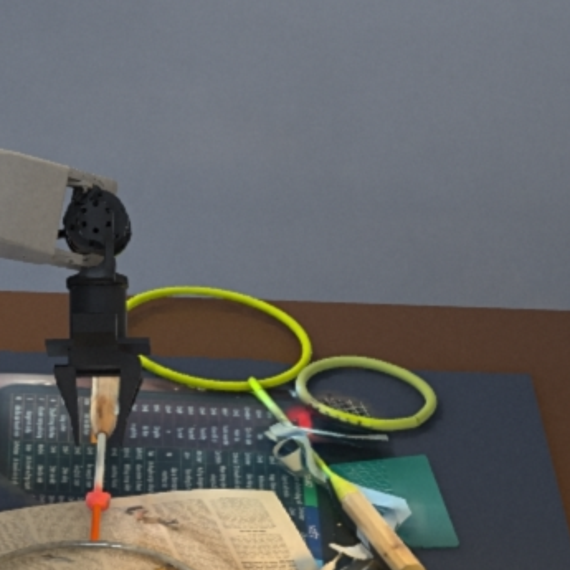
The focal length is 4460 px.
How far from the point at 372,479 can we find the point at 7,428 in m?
0.371

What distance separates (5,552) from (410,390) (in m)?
0.605

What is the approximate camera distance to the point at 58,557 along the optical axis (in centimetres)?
417.0

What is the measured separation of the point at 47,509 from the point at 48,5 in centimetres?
208.6

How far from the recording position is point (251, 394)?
15.005 feet

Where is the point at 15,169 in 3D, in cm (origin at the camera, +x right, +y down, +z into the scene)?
(-26.2, -11.3, 434.3)

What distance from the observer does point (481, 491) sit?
4.410m

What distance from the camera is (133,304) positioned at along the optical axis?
4.749m

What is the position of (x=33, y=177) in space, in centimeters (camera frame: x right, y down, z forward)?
(-24.5, -10.5, 435.0)

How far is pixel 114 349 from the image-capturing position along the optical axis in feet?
14.270

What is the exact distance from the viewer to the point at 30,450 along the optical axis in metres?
4.417

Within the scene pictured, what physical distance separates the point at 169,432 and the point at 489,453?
324 millimetres

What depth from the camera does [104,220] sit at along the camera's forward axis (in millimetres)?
4365

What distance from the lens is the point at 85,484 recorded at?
4353 mm
